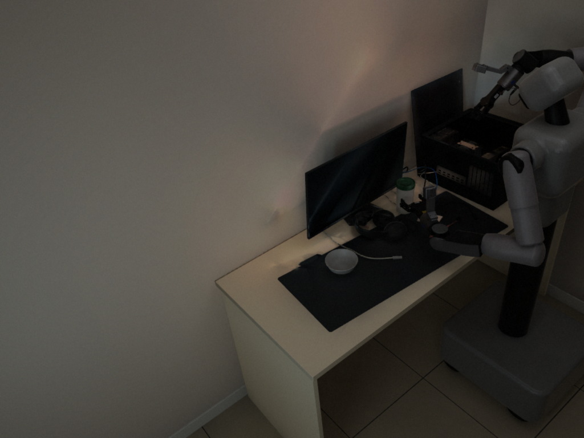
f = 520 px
<question>Is pixel 495,325 in excess of 330 centimetres from the lens? Yes or no?</question>
<answer>No</answer>
<question>What distance separates the black monitor at 340,175 from the camera?</question>
<answer>Approximately 201 centimetres</answer>
<question>Please tell me the depth of the black headphones at 388,219 as seen from the camera.</question>
<answer>Approximately 213 centimetres</answer>
<question>Along the viewing direction, how far away is the white bowl at 348,263?</question>
<answer>Approximately 199 centimetres</answer>
<question>How far away does pixel 225,430 sit from the point where this was shot?</question>
<answer>Approximately 233 centimetres</answer>
